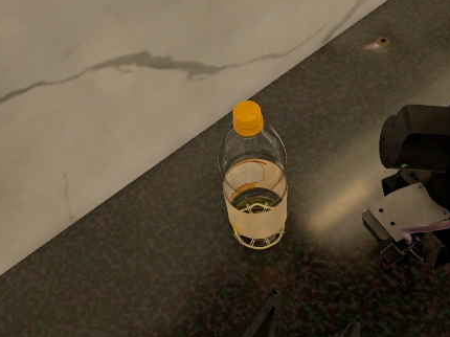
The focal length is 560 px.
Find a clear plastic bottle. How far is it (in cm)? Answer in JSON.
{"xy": [254, 222], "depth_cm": 71.8}
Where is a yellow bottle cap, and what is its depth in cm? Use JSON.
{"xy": [242, 114], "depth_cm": 58.7}
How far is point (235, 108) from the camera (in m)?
0.593
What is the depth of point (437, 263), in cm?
68.1
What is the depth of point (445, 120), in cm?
55.7
